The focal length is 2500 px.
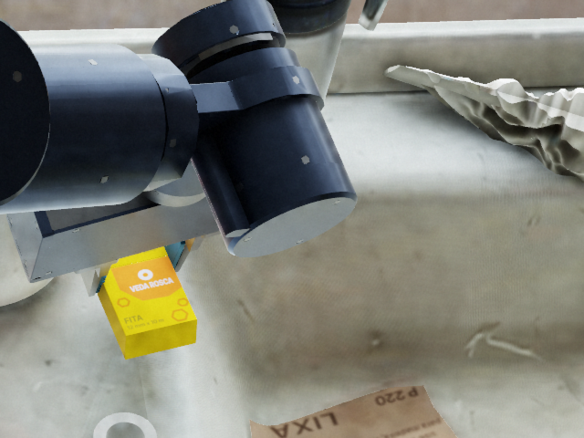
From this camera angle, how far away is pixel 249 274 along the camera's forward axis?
1602 mm

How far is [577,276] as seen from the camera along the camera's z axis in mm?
1650

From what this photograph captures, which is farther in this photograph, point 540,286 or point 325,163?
point 540,286

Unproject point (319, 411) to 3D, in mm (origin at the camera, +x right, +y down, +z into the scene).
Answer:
(18, 124, 1620)

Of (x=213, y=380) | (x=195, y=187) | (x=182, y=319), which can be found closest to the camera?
(x=195, y=187)

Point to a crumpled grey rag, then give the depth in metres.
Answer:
(577, 122), 1.603 metres

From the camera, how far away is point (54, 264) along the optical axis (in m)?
1.348

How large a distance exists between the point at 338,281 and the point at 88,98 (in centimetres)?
57.2

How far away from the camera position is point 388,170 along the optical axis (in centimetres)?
160.8

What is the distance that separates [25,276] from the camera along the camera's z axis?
4.849 feet

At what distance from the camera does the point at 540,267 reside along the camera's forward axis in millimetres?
1642

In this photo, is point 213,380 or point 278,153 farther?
point 213,380

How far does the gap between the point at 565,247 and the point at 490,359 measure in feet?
0.295

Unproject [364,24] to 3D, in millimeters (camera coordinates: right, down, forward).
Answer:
(45, -122, 1564)

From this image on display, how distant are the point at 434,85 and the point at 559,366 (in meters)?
0.208

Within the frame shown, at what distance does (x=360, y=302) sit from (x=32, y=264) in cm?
34.0

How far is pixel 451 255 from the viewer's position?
1626 mm

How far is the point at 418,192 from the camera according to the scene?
1.605 metres
